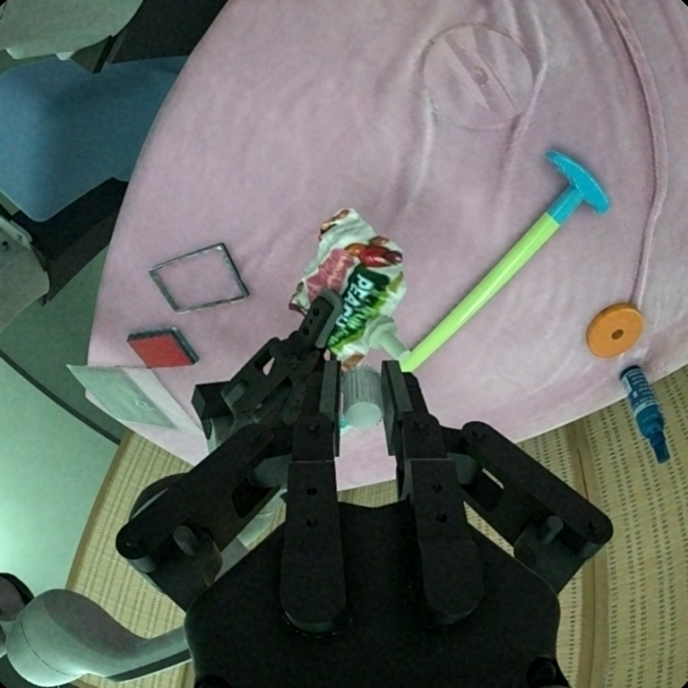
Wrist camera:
Q: how far r the fingers from the dark blue bottle at column 653, row 422
Use mm. Answer in a sentence.
A: The gap between the jaw tips and the dark blue bottle at column 653, row 422 is about 431 millimeters.
Q: How far is the orange round disc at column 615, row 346 from the end of the gripper fingers, in mm? Answer in a sentence.
A: The straight-line distance between the gripper tips and the orange round disc is 389 millimeters.
